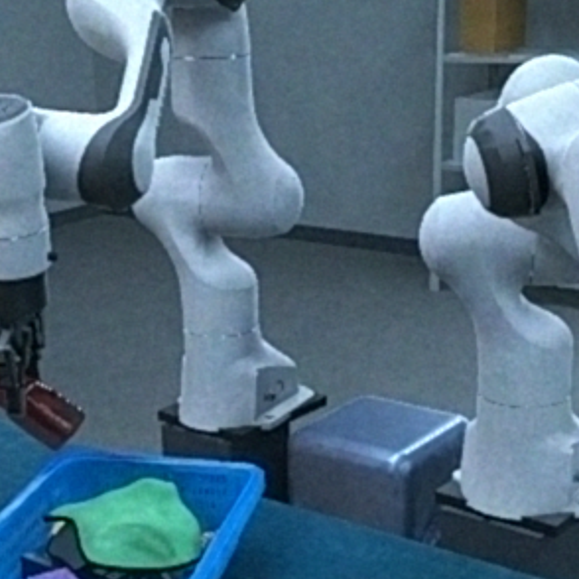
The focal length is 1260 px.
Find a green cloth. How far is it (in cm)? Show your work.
Pixel: (99, 534)
Edge pixels: (61, 525), (198, 525)
Size in pixels = 198 - 61 = 137 px
Actual size ≈ 15.4 cm
Distance from the camera = focal length * actual size / size in pixels = 1260 * 15.4 / 137 = 141.6 cm
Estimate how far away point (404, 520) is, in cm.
170.4
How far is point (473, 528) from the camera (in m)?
1.568
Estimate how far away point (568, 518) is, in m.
1.517
